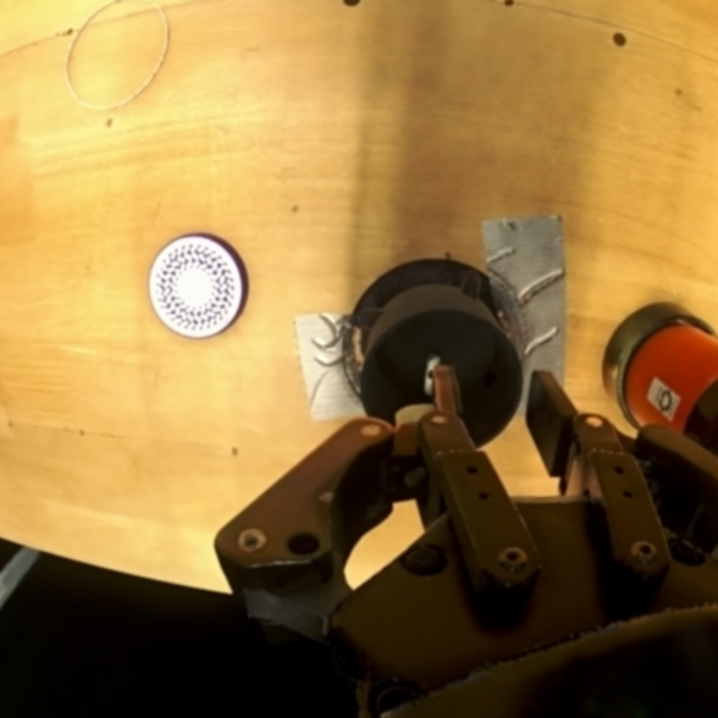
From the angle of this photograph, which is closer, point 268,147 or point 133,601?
point 268,147

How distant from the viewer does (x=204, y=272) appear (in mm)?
279

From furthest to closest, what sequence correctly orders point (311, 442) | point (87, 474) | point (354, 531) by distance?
point (87, 474) → point (311, 442) → point (354, 531)

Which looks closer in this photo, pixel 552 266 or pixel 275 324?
pixel 552 266

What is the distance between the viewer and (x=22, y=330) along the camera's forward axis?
12.33 inches

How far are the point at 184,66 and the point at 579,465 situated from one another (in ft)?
0.977

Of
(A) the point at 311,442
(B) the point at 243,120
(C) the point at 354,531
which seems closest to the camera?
(C) the point at 354,531

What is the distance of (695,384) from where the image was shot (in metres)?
0.190

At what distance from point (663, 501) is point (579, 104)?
231 mm

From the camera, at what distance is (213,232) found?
10.97 inches

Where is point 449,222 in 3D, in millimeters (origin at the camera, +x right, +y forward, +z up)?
(51, 264, 79)

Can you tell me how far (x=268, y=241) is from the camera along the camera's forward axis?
0.278m

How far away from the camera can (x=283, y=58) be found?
24.1 centimetres

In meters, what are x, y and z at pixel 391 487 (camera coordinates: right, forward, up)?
(0.009, 0.126, -0.035)

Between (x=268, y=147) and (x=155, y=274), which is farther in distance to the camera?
(x=155, y=274)

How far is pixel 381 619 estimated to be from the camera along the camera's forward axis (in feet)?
0.229

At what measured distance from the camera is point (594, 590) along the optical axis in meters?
0.071

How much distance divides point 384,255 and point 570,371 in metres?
0.138

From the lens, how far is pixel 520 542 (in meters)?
0.075

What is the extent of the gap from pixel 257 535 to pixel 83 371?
0.301 metres

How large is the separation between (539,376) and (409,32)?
0.210m

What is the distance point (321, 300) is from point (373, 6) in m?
0.182

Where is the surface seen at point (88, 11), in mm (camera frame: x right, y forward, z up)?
(-188, 234, 242)
